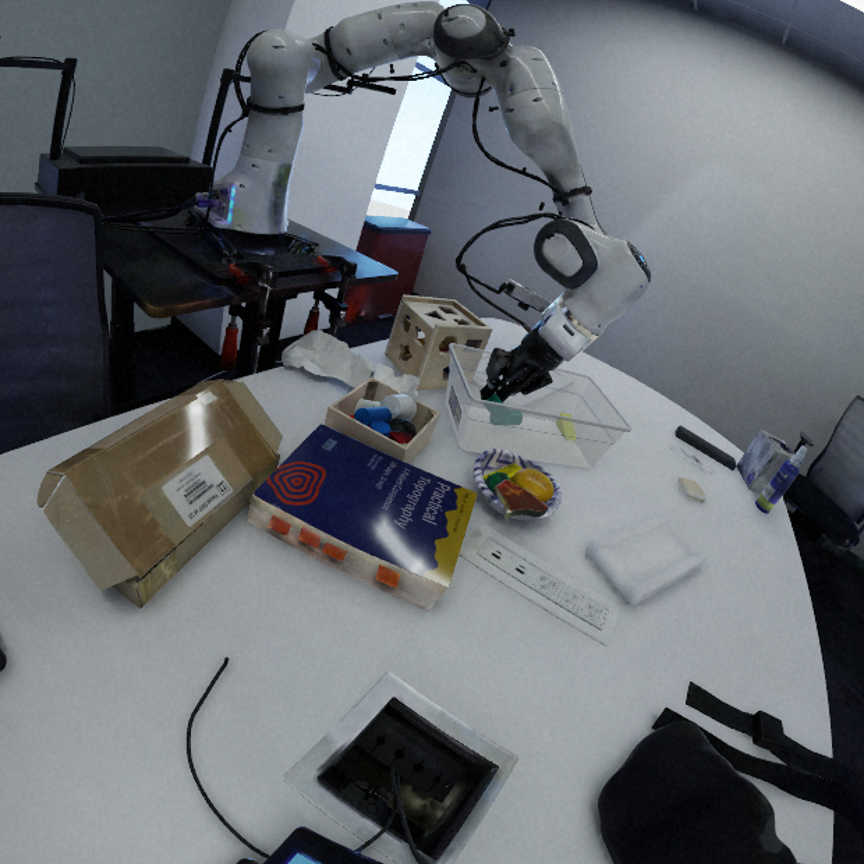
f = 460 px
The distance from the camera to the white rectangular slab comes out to 64.4 centimeters.
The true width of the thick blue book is 24.1 centimeters.
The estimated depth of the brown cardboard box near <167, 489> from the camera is 40.5 centimeters.
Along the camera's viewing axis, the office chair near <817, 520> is 153.1 centimeters out.
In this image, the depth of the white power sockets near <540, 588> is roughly 55.5 centimeters.
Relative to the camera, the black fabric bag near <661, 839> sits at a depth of 23.7 centimeters.
